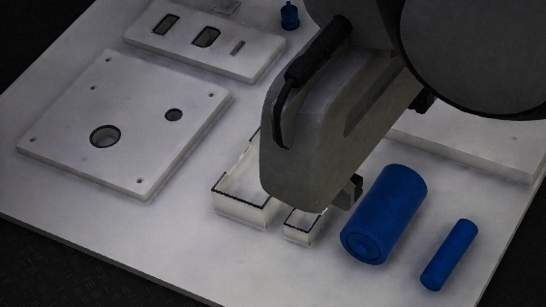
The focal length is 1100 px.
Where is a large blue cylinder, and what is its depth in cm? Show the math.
Location: (388, 208)
Opposite edges: (355, 258), (413, 170)
Size in the image = √((413 − 355)² + (258 − 170)²) = 105 px
Real size ≈ 6.6 cm
Distance = focal length × real size ÷ size in the image = 1100 × 6.6 ÷ 105 = 69.1 cm
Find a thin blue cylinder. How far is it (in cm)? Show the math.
Location: (449, 257)
Opposite edges: (426, 287), (471, 221)
Size in the image = √((471 − 426)² + (287 − 221)²) = 80 px
Real size ≈ 5.1 cm
Distance = focal length × real size ÷ size in the image = 1100 × 5.1 ÷ 80 = 70.1 cm
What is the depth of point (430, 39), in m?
0.394
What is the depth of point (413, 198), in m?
0.676
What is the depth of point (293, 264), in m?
0.679
